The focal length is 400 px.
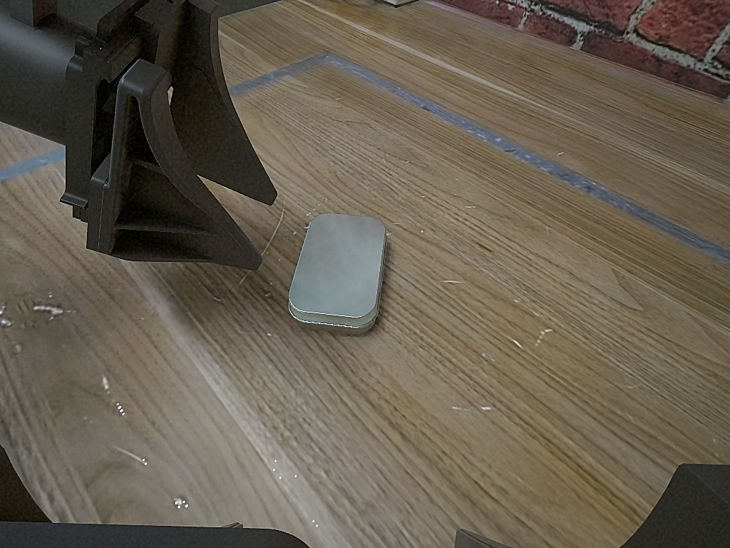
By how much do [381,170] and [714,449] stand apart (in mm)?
315

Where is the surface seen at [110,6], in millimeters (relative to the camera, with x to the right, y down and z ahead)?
(-925, -974, 1459)

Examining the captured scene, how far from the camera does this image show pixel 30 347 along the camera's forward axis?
0.266 meters

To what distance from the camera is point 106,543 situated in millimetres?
35

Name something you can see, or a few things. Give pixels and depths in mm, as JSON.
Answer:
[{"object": "small tin can", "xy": [338, 297], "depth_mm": 267}]

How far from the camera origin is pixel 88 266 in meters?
0.310

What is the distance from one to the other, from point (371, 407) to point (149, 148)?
0.181 m

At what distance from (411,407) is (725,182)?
384 mm

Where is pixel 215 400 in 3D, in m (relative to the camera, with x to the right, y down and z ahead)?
(-0.091, 0.077, 0.245)

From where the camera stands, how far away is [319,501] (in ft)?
0.695

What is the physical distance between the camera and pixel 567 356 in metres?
0.266

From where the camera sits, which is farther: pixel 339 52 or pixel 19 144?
pixel 339 52

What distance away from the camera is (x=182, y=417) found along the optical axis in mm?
239

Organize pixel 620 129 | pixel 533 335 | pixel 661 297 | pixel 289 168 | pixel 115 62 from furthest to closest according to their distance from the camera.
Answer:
pixel 620 129
pixel 289 168
pixel 661 297
pixel 533 335
pixel 115 62

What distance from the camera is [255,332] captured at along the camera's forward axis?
0.903ft

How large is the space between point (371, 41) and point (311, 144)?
0.264 meters

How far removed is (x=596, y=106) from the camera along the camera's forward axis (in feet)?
1.538

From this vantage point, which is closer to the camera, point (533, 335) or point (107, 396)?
point (107, 396)
